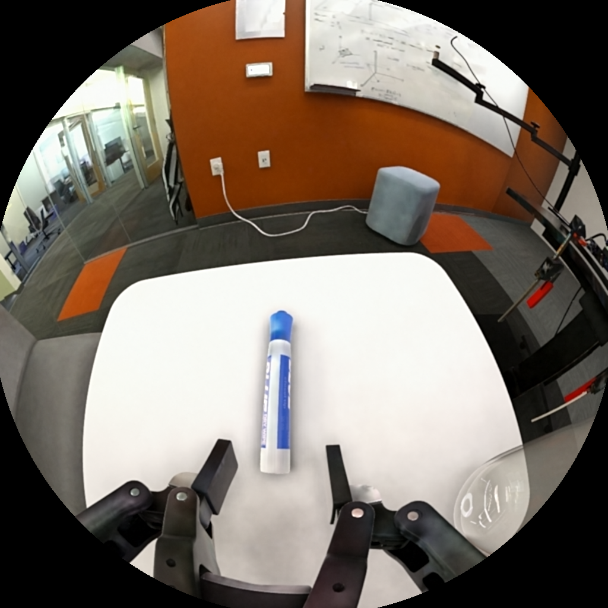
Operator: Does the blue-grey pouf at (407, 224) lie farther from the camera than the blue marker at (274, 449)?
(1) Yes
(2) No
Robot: (1)
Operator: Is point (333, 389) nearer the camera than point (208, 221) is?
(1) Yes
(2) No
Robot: (1)
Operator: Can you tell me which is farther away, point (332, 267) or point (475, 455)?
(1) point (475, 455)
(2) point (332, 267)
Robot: (2)
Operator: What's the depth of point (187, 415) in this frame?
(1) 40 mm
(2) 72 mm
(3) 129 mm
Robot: (3)
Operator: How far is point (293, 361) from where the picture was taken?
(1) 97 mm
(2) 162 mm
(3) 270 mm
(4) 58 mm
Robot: (2)
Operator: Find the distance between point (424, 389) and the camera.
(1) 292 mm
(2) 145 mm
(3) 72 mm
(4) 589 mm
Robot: (2)
